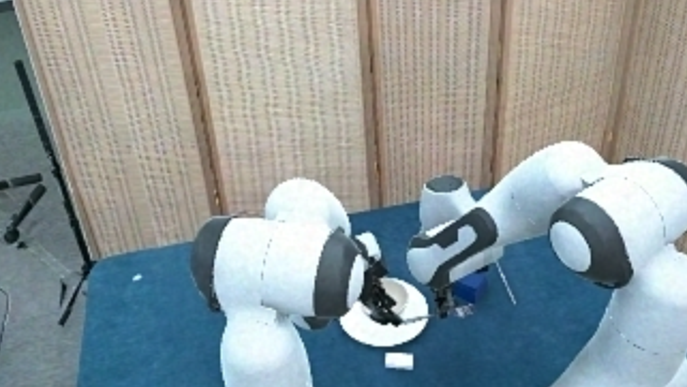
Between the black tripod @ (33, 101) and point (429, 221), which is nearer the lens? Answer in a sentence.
Of point (429, 221) and the black tripod @ (33, 101), the camera is closer to point (429, 221).
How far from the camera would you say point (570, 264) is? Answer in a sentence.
Looking through the camera, point (570, 264) is about 3.1 feet away.
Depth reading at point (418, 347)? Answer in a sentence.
Point (418, 347) lies at roughly 5.5 feet from the camera.
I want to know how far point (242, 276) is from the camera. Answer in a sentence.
From where the picture was taken, point (242, 276) is about 2.9 feet away.
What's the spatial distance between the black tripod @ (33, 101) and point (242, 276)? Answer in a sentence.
As the crow flies, the black tripod @ (33, 101) to point (242, 276) is 5.3 feet.
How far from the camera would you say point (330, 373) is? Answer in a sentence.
The distance between the lens and point (330, 373) is 5.4 feet.
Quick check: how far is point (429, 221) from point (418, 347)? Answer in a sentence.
In the real scene, point (429, 221) and point (418, 347) are separated by 1.4 feet, point to point.
